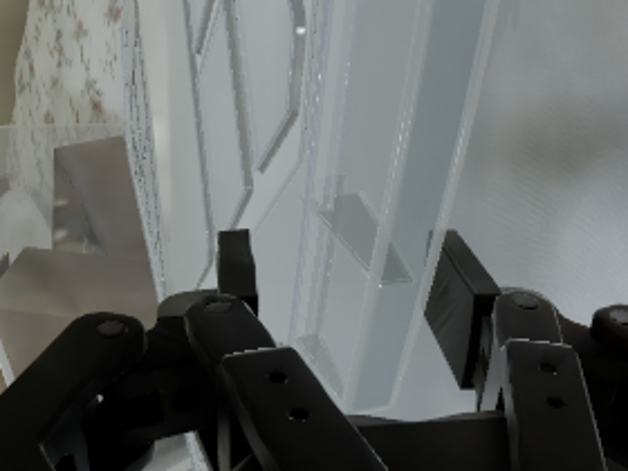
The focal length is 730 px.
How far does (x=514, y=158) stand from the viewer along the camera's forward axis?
0.291 m

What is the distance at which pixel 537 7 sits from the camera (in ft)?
0.872

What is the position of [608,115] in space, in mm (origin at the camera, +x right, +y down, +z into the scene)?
(119, -50, 279)

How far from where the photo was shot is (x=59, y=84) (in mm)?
1143

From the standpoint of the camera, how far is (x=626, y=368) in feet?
0.416

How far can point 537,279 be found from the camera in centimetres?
31.3

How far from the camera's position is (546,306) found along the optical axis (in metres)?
0.132

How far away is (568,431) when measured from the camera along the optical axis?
0.089m

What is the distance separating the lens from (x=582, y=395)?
9.7cm

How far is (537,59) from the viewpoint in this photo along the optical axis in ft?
0.897
